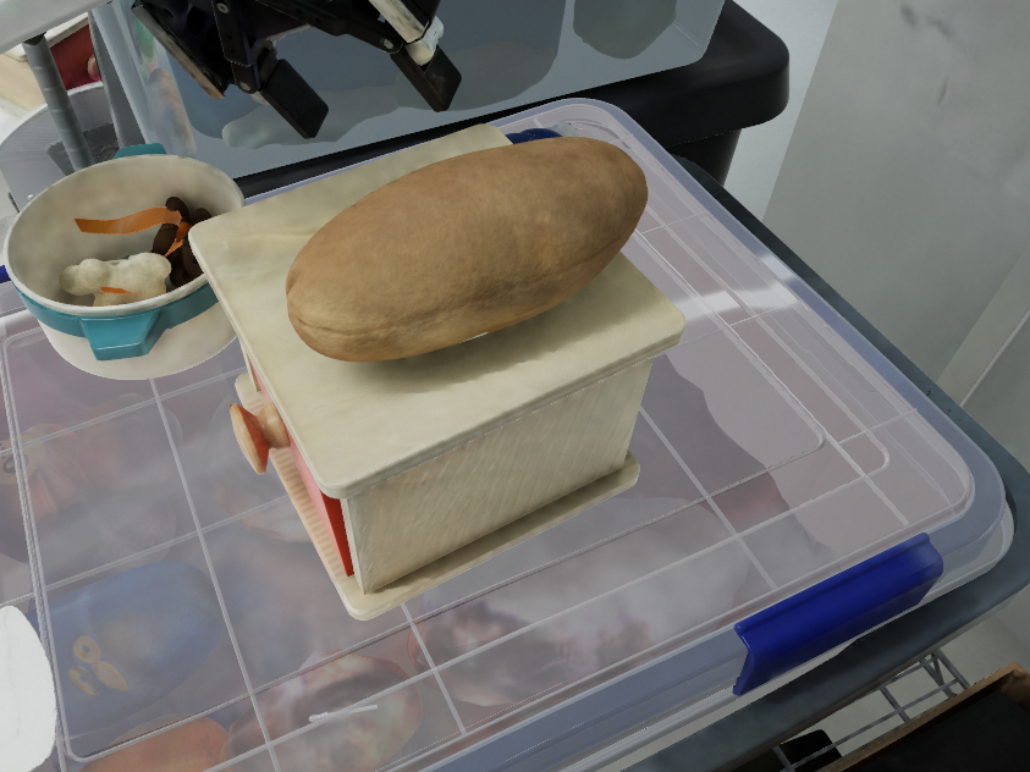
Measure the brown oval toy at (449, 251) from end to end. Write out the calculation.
Physical size ~ 13.3 cm
Opposite edges: (287, 306), (647, 186)
Size in the image = sqrt((647 - 287)**2 + (306 - 186)**2) = 379 px
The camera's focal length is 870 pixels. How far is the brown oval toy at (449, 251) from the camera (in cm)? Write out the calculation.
Depth = focal length * physical size / size in the image = 870 * 13.3 / 379 = 30.5 cm
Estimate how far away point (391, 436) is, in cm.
29.4
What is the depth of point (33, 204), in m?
0.462
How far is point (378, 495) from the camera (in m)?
0.312
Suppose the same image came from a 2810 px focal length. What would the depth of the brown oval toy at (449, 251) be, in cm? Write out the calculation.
Depth = focal length * physical size / size in the image = 2810 * 13.3 / 379 = 98.6 cm
